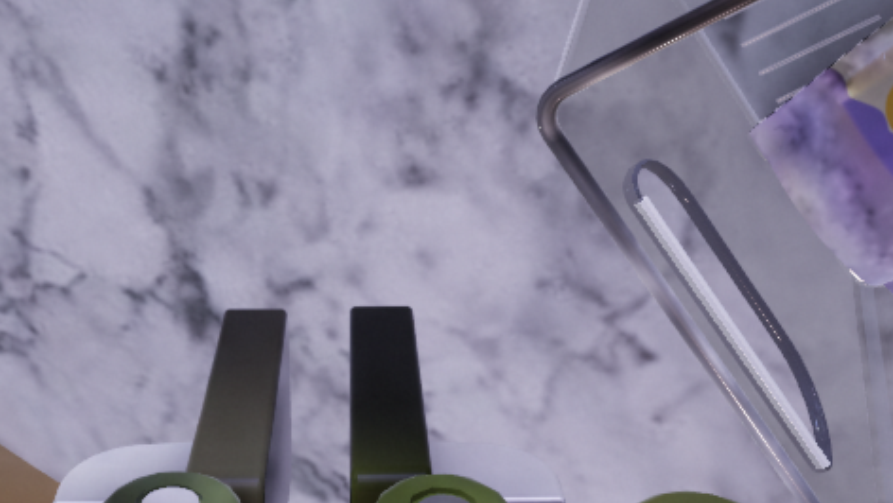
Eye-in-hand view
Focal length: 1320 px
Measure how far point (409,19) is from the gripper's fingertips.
The Euclidean distance from the gripper fingertips to point (409,19) is 23.3 centimeters.
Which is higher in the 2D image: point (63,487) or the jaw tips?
The jaw tips are higher in the 2D image.
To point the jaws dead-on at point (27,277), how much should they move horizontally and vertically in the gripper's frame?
Aligning the claw with point (27,277) in the tool frame takes 10.9 centimeters to the left and 11.2 centimeters down.
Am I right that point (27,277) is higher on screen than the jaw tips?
Yes.
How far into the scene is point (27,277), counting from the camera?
Relative to the camera, point (27,277) sits at a depth of 46.0 centimeters.
